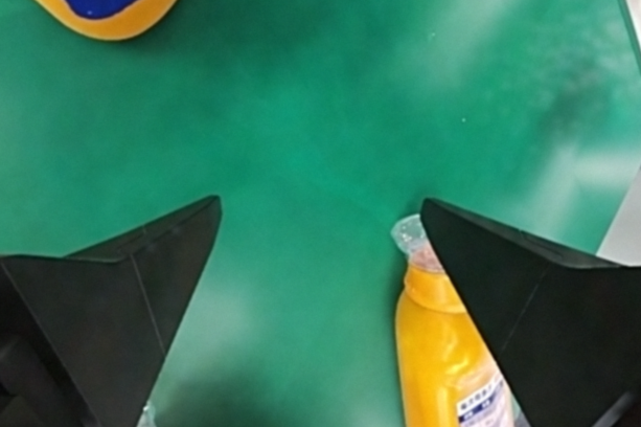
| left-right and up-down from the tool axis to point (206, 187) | 0.070 m left / 0.016 m down |
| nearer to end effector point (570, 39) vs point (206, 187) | Point (206, 187) |
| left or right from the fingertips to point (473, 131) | Right |
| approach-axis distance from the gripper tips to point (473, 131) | 0.161 m |
